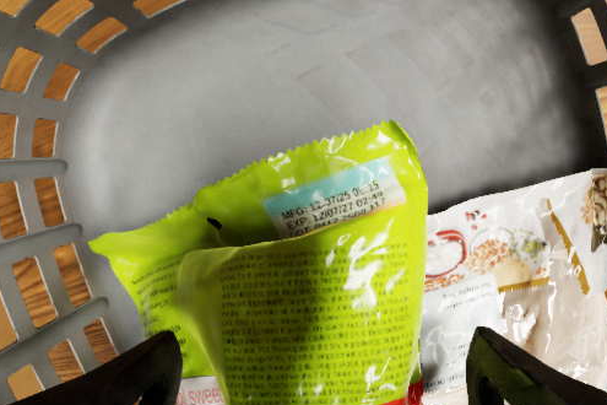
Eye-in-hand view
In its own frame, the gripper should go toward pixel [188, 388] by 0.05 m left and 0.03 m down.
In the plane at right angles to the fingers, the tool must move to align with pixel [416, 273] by 0.03 m right and 0.02 m up.
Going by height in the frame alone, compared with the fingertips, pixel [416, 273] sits higher.
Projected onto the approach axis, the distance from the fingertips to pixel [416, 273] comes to 0.01 m.
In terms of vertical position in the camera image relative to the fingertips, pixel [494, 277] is further up.
